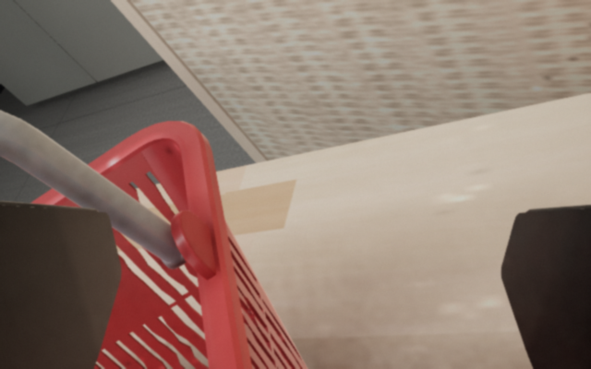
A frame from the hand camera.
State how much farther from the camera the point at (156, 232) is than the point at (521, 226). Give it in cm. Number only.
6.9
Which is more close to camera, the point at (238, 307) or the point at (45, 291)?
point at (45, 291)
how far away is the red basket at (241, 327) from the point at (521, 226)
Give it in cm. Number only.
8.2
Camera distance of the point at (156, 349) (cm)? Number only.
26.5
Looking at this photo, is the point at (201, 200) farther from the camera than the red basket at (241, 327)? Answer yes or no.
Yes.
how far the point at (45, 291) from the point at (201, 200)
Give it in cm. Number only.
11.5
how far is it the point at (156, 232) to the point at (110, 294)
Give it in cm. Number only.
6.7
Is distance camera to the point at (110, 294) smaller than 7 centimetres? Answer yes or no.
No.
